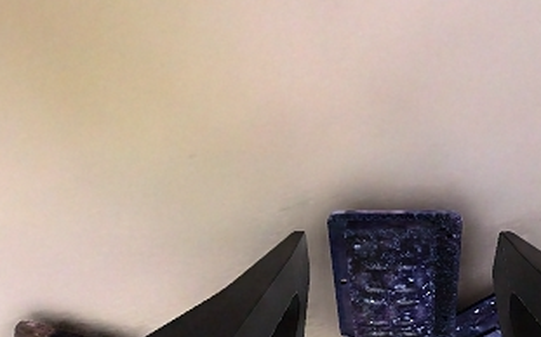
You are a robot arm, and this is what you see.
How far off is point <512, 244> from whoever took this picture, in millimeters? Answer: About 83 millimeters
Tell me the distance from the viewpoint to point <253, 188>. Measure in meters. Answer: About 0.114 meters
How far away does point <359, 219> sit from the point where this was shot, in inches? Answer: About 4.1 inches
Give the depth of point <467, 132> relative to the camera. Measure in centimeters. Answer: About 9.3 centimeters
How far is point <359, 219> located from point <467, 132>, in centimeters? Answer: About 3.3 centimeters
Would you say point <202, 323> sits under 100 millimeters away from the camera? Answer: Yes
